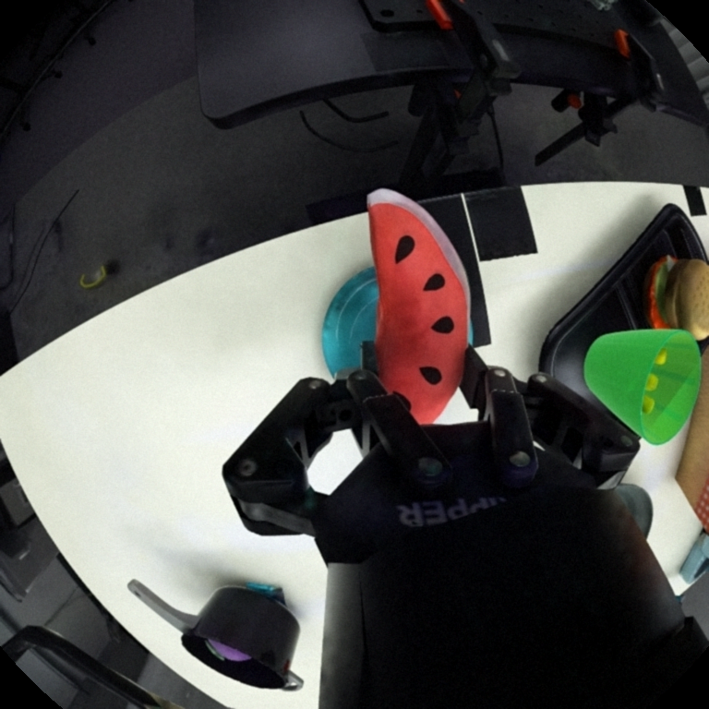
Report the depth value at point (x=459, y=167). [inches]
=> about 34.7in
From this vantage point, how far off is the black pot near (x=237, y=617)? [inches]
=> about 8.2in
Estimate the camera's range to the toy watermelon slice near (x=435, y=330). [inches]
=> about 5.7in
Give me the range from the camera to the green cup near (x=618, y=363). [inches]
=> about 6.2in
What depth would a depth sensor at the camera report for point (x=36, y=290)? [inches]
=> about 38.6in
